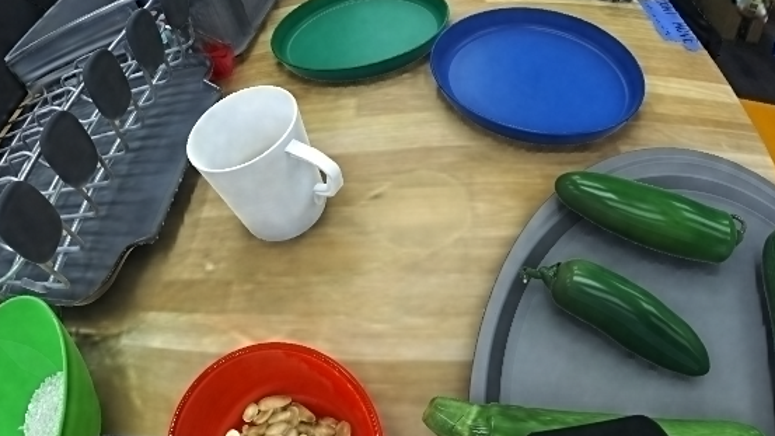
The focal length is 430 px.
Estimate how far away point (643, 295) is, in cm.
19.3
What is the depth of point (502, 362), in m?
0.23
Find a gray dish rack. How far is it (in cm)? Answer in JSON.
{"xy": [49, 225], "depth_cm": 22.1}
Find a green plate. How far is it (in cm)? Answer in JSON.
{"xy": [369, 46], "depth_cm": 38.4}
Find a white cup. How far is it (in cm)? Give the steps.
Location: (227, 145)
Opposite edges: (223, 199), (305, 129)
Apparent size = √((305 - 223)² + (199 - 129)²) = 108 px
True size ≈ 6.5 cm
Depth = focal length · true size / apparent size = 430 · 6.5 / 108 = 25.9 cm
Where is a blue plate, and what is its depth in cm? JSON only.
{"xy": [548, 70], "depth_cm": 32.4}
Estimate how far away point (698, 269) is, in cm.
22.0
